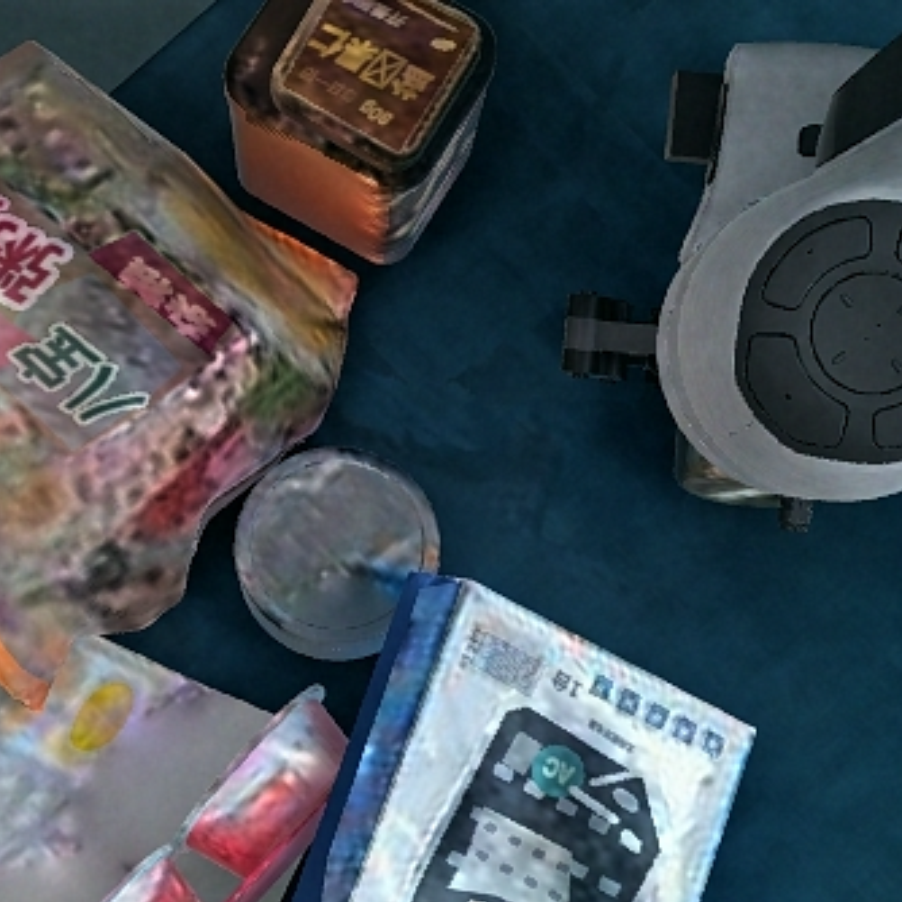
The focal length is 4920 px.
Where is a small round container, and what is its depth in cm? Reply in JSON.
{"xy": [295, 530], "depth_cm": 158.5}
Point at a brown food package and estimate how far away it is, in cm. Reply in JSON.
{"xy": [365, 128], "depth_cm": 152.6}
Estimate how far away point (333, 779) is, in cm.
152.9
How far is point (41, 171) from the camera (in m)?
1.588
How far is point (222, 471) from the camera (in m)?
1.583
